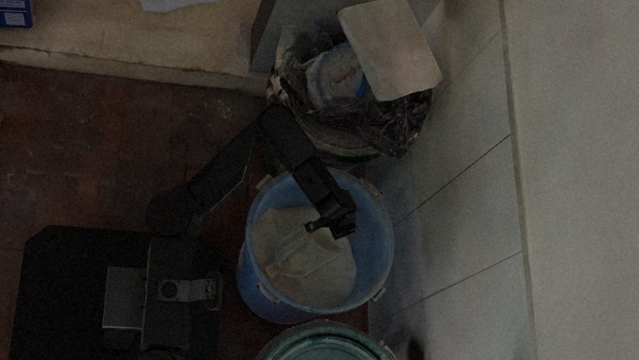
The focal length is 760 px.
In this picture, how far from the camera is the blue bucket near (267, 302)? Reply in plain English.
The distance from the camera to the blue bucket near (267, 302) is 2.43 m.
Tell me the distance from the camera to the black crumpled plastic bag near (301, 82). Reply in plain English.
Looking through the camera, the black crumpled plastic bag near (301, 82) is about 2.41 m away.
Can you tell how far the cream plastic scoop near (299, 245) is from the camera? Reply in plain English.
The depth of the cream plastic scoop near (299, 245) is 2.47 m.
How far from the camera would you say point (433, 73) is? Reply in plain English.
From where the picture was taken, point (433, 73) is about 2.26 m away.
